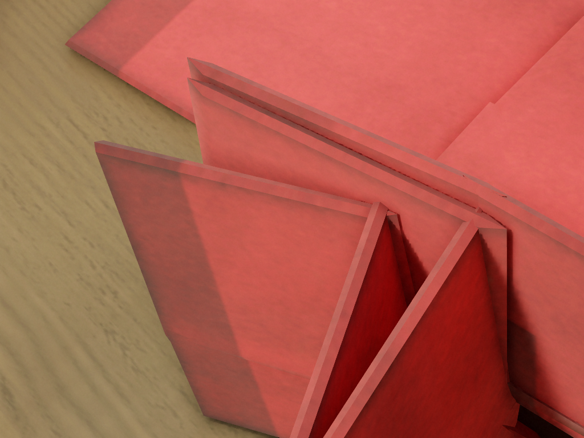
Give an estimate of the distance between pixel (333, 224) and pixel (48, 136). Use inches.
~8.3 in
What distance separates pixel (333, 224) from the camera, in inches?
~19.4 in
Pixel (359, 299) nearer to the lens than pixel (528, 128)?
Yes
Pixel (48, 136) and pixel (367, 398): which one is nearer to the camera?
Pixel (367, 398)
What's the depth of pixel (260, 250) in this frame, in inches?
~20.3 in
how far away is pixel (43, 151) from the camera in this shot
Use inches.
~26.7 in
